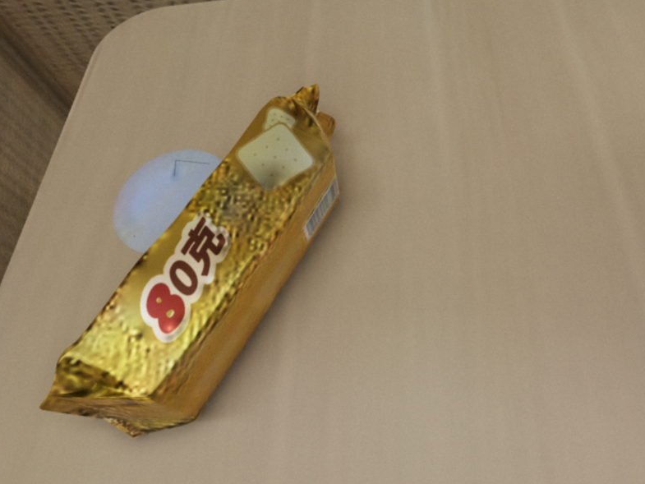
What's the 3D distance the spot at <108, 352> to the gold biscuit packet at pixel <120, 375>?
The direct distance between the spot at <108, 352> and the gold biscuit packet at pixel <120, 375> works out to 0.011 m.

What is the depth value of the gold biscuit packet at pixel <120, 375>?
The distance between the lens and the gold biscuit packet at pixel <120, 375> is 0.196 m.

Is the spot at <380, 157> in front of the spot at <401, 445>, as seen from the camera?
no

Looking at this photo, what's the depth of the spot at <16, 269>?
Measured from the camera, the spot at <16, 269> is 0.303 m away.

the camera and the spot at <142, 43> less than 0.2 m apart?
no

